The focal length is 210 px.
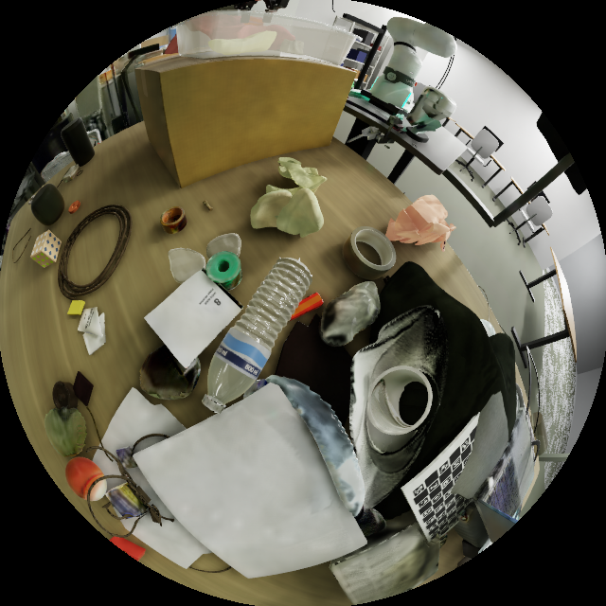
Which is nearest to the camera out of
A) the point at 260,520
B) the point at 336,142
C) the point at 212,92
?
the point at 260,520

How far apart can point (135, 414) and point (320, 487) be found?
270mm

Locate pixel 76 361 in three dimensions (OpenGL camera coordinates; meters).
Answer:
(-0.386, -0.099, -0.199)

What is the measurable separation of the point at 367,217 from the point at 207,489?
1.861 ft

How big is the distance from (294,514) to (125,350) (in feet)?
1.079

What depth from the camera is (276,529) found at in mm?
158

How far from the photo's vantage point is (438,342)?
214mm

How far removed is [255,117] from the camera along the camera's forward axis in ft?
1.006

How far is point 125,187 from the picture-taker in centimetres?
32.4

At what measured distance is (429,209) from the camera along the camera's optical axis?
1.172 ft

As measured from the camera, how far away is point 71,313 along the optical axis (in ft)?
0.693

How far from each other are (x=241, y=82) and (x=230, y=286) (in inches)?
14.64

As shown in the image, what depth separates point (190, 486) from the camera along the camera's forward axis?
0.571 feet

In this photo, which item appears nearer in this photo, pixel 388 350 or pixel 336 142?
pixel 388 350

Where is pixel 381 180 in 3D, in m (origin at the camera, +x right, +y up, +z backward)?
(0.225, 0.353, -0.509)

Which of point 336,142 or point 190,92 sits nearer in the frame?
point 190,92

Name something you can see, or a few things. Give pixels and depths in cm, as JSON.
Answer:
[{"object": "mottled blue-grey packaging", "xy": [325, 437], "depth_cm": 20.6}, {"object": "cardboard box", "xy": [189, 128], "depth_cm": 24.3}, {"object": "plastic bottle", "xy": [239, 343], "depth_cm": 22.8}, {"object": "tape roll", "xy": [370, 237], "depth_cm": 38.3}, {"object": "white tag", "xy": [95, 337], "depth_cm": 22.2}, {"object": "small hollow cylinder", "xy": [172, 212], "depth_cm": 31.3}]

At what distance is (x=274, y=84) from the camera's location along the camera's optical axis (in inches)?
9.77
